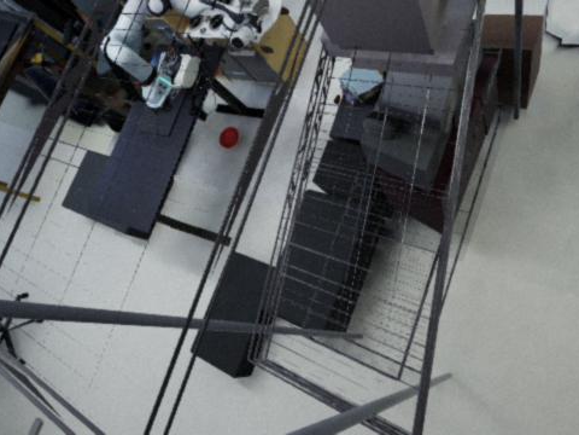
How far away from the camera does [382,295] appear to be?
2.348 meters

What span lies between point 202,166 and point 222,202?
41.4 centimetres

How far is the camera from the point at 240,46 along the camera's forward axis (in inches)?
93.70

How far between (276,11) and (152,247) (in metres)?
1.991

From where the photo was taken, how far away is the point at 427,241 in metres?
2.308

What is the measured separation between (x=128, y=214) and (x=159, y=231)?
34.00 inches

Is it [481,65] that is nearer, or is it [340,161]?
[481,65]

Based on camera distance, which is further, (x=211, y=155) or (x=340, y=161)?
(x=211, y=155)

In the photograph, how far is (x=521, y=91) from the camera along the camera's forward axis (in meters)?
2.105

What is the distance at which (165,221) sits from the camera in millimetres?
2798

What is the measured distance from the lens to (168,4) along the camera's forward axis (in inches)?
87.67

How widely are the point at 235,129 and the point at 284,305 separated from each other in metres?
1.549

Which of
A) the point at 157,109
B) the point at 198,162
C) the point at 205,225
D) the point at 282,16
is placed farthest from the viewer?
the point at 198,162

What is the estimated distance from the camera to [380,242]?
244.5 centimetres

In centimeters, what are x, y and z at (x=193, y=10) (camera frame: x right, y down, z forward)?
(-52.1, -113.1, 227.9)

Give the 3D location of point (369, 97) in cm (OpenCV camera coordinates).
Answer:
(43.3, -64.8, 216.7)

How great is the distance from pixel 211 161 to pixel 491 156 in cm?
207.1

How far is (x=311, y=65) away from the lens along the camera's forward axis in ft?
10.155

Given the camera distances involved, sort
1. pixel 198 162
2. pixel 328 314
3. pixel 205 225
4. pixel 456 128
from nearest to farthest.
1. pixel 456 128
2. pixel 328 314
3. pixel 205 225
4. pixel 198 162

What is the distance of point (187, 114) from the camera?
2521mm

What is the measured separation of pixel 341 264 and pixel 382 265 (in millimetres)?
349

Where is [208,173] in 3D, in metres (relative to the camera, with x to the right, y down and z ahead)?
(-0.641, -0.349, 3.293)

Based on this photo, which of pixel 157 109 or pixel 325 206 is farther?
pixel 157 109
